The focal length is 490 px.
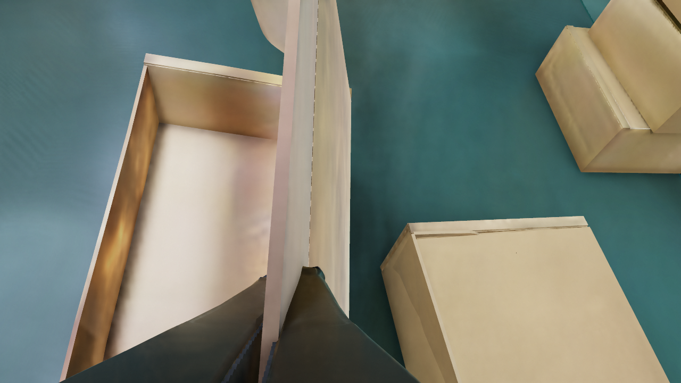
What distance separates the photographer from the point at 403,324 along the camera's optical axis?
27.3 centimetres

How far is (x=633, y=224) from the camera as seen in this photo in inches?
14.56

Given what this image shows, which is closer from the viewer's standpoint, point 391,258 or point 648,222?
point 391,258

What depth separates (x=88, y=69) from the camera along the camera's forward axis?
344mm

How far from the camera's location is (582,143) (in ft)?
1.27

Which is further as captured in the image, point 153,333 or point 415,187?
point 415,187

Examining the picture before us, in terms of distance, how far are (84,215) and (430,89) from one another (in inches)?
10.75

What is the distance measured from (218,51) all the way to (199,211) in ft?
0.52

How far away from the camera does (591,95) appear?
0.38m

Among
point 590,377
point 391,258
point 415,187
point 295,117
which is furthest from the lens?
point 415,187

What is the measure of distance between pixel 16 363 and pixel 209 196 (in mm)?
123

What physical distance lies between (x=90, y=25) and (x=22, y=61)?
56 mm

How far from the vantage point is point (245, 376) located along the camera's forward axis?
5.0 centimetres

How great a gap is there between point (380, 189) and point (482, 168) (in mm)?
87

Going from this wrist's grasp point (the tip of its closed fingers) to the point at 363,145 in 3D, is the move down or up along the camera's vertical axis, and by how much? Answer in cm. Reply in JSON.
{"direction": "up", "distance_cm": 5.4}

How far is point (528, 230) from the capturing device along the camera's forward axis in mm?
275

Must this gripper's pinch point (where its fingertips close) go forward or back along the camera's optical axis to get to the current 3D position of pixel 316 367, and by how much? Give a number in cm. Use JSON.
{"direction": "back", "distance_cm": 5.1}

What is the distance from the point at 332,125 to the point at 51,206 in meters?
0.20

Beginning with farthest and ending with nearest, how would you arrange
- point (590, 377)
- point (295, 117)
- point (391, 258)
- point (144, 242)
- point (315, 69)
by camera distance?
point (391, 258), point (144, 242), point (590, 377), point (315, 69), point (295, 117)

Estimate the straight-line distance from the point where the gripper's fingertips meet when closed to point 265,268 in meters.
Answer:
0.18

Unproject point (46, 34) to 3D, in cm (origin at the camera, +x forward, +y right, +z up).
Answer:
(35.3, -21.2, 11.3)

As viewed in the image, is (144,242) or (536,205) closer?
(144,242)

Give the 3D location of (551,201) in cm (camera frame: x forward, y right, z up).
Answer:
(36.6, 15.7, -0.7)

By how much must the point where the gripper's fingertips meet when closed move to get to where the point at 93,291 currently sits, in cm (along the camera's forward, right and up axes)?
(11.2, -9.6, -2.2)

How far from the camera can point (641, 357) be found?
0.798 ft

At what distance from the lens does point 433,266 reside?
0.24 metres

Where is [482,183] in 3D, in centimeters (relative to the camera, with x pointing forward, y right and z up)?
(36.1, 10.5, 0.6)
